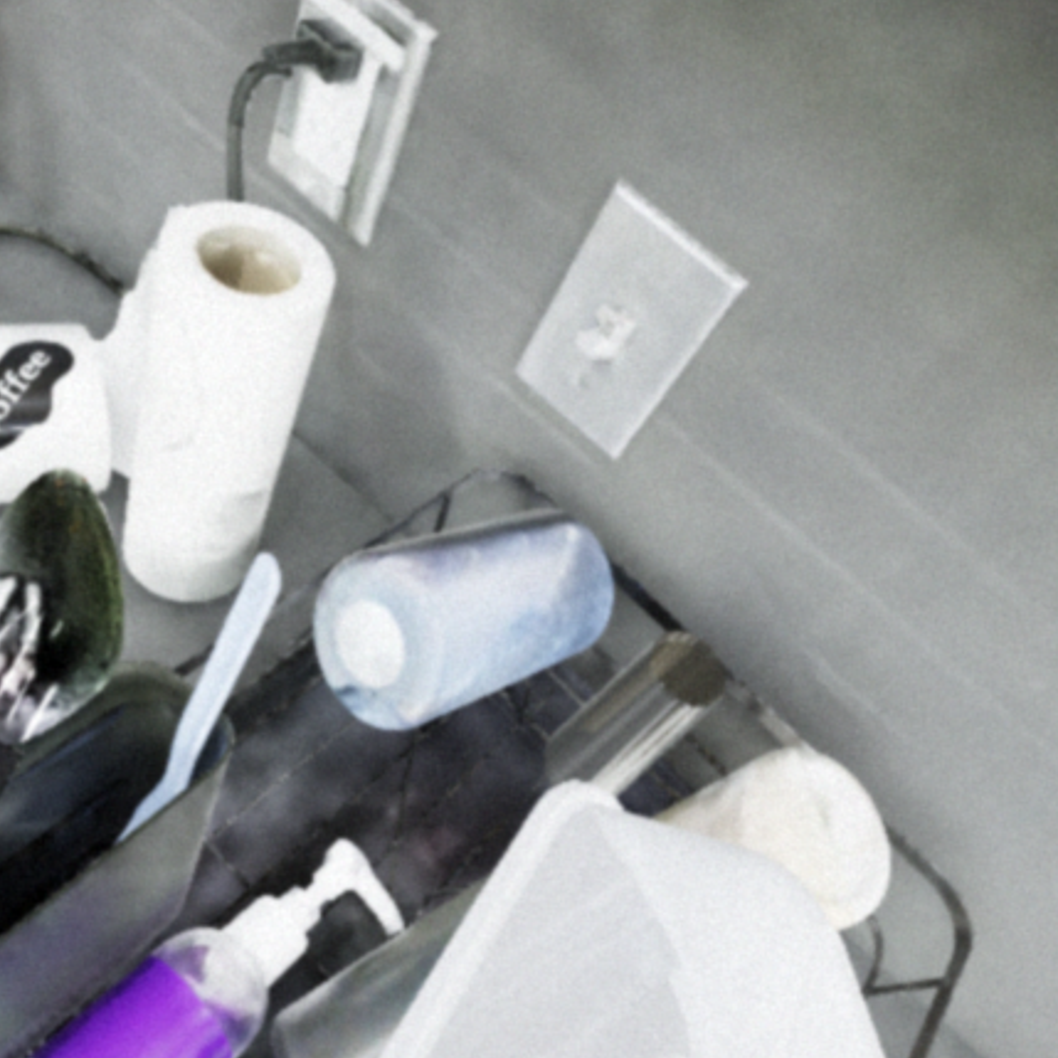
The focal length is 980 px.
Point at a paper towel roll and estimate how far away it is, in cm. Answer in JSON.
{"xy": [203, 284], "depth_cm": 36.0}
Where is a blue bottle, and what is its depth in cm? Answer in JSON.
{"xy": [403, 639], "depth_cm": 37.6}
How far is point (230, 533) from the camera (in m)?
0.471
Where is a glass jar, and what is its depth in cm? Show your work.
Pixel: (652, 691)
Edges: (604, 687), (664, 751)
Size in the image = sqrt((664 - 604)**2 + (751 - 687)**2) = 88 px
Real size ~ 3.9 cm
Distance from the camera = focal length * real size / size in the image = 980 * 3.9 / 88 = 43.4 cm
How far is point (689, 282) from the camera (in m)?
0.389
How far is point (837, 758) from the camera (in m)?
0.485
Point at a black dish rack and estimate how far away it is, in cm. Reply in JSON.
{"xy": [908, 854], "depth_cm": 44.4}
